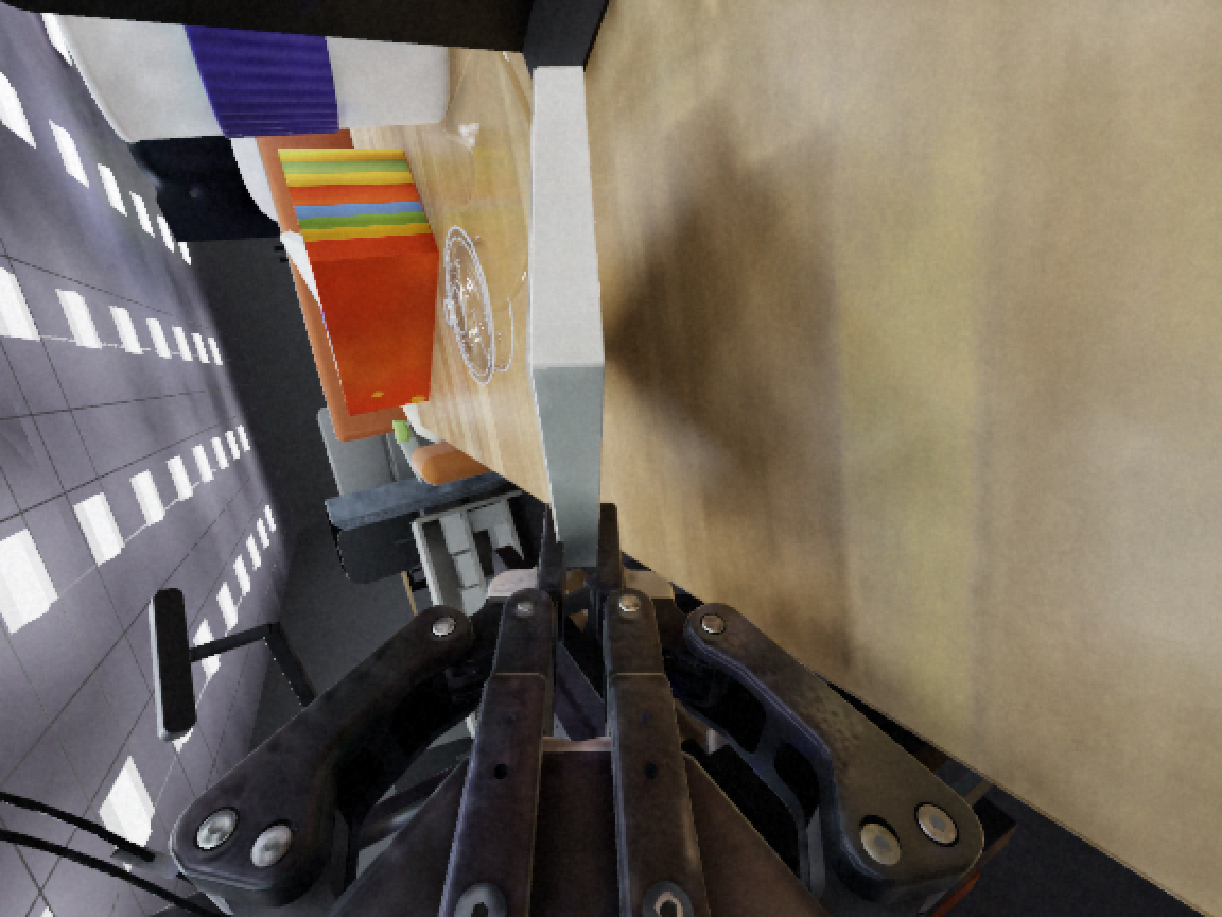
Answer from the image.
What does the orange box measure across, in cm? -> 9.6 centimetres
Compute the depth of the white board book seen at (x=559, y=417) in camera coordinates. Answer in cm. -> The camera is 8.6 centimetres from the white board book seen at (x=559, y=417).
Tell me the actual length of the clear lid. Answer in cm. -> It's about 8.8 centimetres long.
